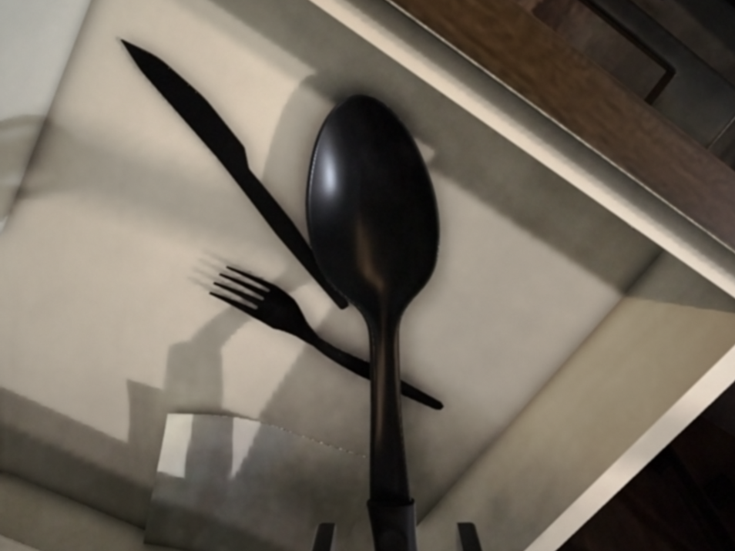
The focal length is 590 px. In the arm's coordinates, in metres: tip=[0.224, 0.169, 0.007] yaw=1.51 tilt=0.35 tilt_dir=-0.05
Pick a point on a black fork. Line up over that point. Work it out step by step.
Black fork: pixel (283, 316)
Going straight down, the gripper lands at: (395, 395)
Offset right in the picture ≈ -0.060 m
Offset up in the picture ≈ 0.019 m
Picture right, in the arm's axes = (cos(yaw), sin(yaw)) = (cos(1.51), sin(1.51)) = (0.061, 0.998)
Picture up, in the arm's axes = (-sin(yaw), cos(yaw)) = (-0.998, 0.061)
Move = offset right · picture right + offset up · picture up = -0.060 · (0.061, 0.998) + 0.019 · (-0.998, 0.061) = (-0.023, -0.059) m
New position = tip + move = (0.224, 0.169) + (-0.023, -0.059) = (0.201, 0.110) m
Distance to move = √((-0.023)² + (-0.059)²) = 0.063 m
Lined up before the move (within 0.02 m)? 0.063 ≥ 0.02, so no
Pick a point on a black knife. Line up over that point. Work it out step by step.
Black knife: pixel (208, 119)
Going straight down, the gripper lands at: (395, 395)
Offset right in the picture ≈ -0.089 m
Offset up in the picture ≈ 0.123 m
Picture right, in the arm's axes = (cos(yaw), sin(yaw)) = (cos(1.51), sin(1.51)) = (0.061, 0.998)
Picture up, in the arm's axes = (-sin(yaw), cos(yaw)) = (-0.998, 0.061)
Move = offset right · picture right + offset up · picture up = -0.089 · (0.061, 0.998) + 0.123 · (-0.998, 0.061) = (-0.128, -0.081) m
New position = tip + move = (0.224, 0.169) + (-0.128, -0.081) = (0.096, 0.088) m
Distance to move = √((-0.128)² + (-0.081)²) = 0.151 m
Lined up before the move (within 0.02 m)? 0.151 ≥ 0.02, so no
